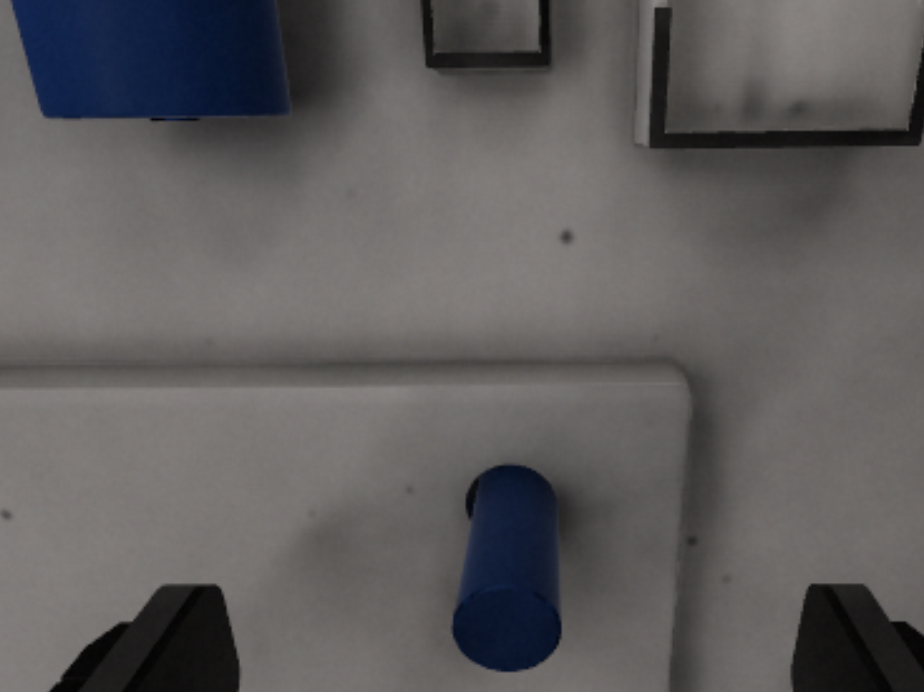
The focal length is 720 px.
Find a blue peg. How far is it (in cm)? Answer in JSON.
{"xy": [519, 519], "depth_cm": 11.6}
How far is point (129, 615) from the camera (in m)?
0.147
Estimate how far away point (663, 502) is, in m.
0.134
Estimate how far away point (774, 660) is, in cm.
16.7
